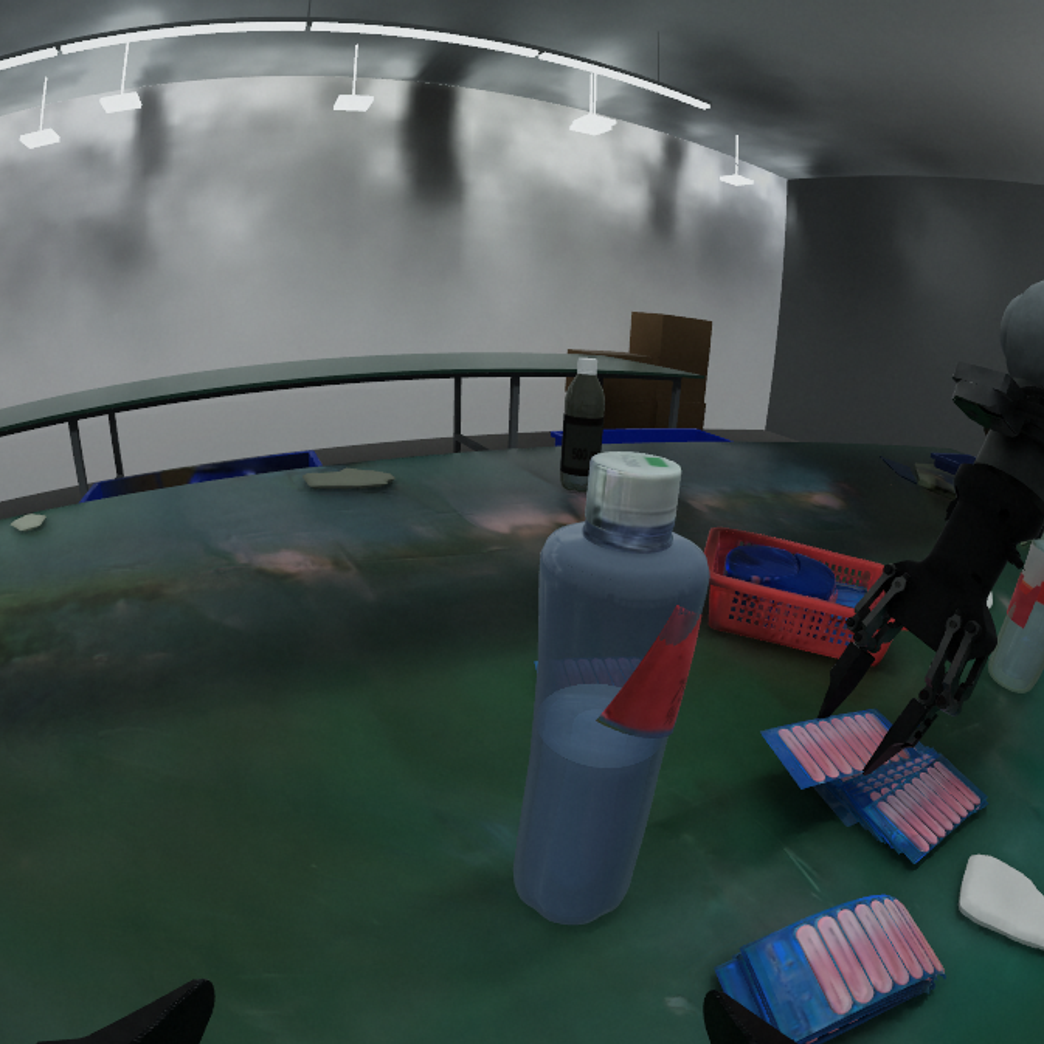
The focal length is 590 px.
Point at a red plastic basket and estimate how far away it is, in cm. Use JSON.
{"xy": [720, 593], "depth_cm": 53.1}
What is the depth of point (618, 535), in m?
0.193
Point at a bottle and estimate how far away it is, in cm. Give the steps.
Pixel: (584, 411)
Edge pixels: (578, 491), (586, 371)
Size in the image = √((586 − 578)² + (491 − 371)²) = 120 px
Actual size ≈ 19.3 cm
Depth = focal length × actual size / size in the image = 590 × 19.3 / 120 = 94.9 cm
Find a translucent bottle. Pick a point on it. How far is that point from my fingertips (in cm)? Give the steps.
Where the fingertips would meet: pixel (454, 997), depth ≈ 8.8 cm
Translucent bottle: pixel (596, 753), depth ≈ 21.6 cm
Ahead = object depth − fingertip depth = 21.6 − 8.8 = 12.8 cm
Right of the fingertips ≈ 4.6 cm
Down from the fingertips ≈ -1.1 cm
Distance = √(ahead² + right² + down²) = √(12.8² + 4.6² + (-1.1)²) = 13.6 cm
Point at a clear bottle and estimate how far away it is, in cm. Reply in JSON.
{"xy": [1033, 618], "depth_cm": 41.0}
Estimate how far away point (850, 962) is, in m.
0.198
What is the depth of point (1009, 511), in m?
0.247
